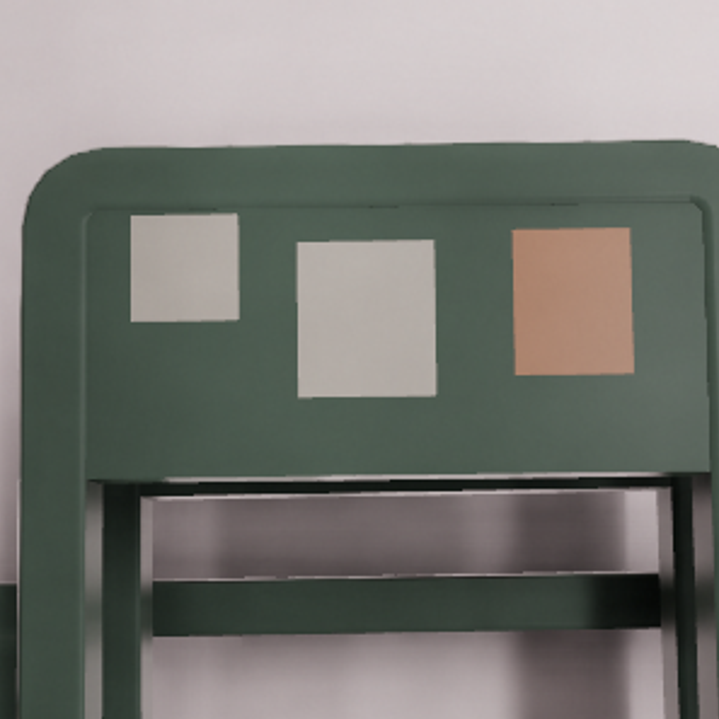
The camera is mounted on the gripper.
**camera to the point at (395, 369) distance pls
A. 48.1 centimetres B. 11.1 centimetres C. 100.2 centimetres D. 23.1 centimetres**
B

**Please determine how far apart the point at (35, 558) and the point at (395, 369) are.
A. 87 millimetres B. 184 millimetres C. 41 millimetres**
C

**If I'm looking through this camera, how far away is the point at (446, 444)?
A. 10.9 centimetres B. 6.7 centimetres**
A

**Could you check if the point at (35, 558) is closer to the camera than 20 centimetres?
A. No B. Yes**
B

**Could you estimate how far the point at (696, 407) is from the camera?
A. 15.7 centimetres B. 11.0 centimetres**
B

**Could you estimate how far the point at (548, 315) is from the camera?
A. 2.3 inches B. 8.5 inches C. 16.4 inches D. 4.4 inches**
D

